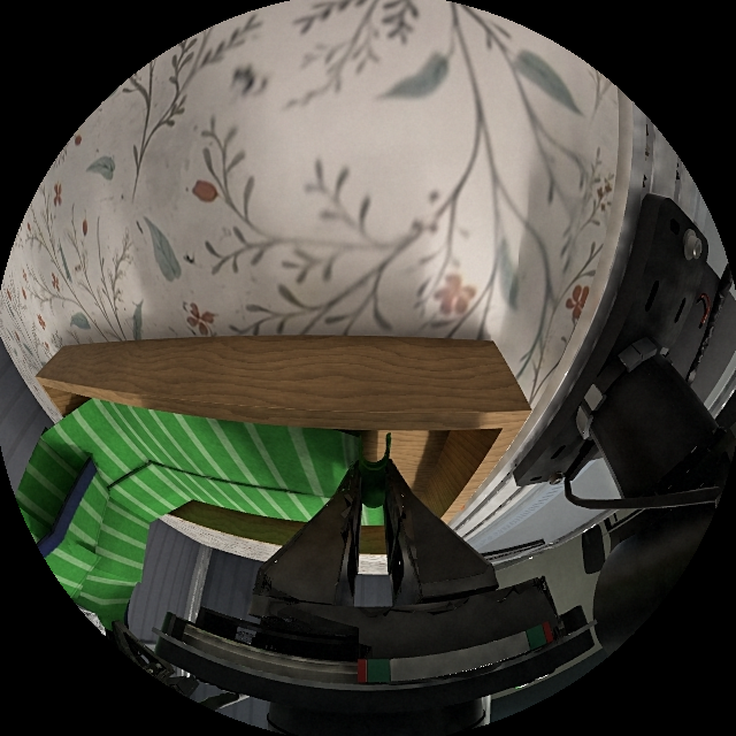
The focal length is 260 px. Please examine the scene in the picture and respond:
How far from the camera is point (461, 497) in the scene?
109mm

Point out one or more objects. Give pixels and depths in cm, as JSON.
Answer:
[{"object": "box", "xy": [480, 414], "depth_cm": 7.0}]

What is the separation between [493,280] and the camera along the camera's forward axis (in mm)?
83

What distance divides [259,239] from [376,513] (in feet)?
0.67

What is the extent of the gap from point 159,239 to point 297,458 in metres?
0.12

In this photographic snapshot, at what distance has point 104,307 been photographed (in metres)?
0.09

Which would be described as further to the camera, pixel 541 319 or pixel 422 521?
pixel 541 319

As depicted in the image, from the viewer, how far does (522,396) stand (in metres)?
0.07

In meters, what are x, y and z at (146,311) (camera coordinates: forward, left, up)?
(0.092, 0.108, 0.028)

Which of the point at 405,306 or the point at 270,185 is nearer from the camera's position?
the point at 270,185

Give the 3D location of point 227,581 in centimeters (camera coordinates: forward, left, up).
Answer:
(60.7, 50.6, -76.6)

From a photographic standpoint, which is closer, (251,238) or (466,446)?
(251,238)

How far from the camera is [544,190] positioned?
5.9 cm

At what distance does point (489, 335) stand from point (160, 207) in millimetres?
143

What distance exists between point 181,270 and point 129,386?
0.05 meters

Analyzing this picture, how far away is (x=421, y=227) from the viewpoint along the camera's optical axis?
0.07 m

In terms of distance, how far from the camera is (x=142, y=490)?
0.562 ft

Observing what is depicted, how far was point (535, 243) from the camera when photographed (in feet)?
0.24
